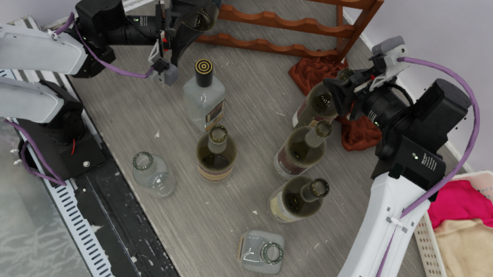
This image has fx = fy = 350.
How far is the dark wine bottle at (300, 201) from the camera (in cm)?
61.5
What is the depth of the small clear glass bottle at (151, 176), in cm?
57.4
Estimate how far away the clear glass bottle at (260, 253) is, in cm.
52.9
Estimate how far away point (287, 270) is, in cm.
75.3
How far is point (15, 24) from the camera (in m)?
0.836
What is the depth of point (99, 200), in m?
0.736
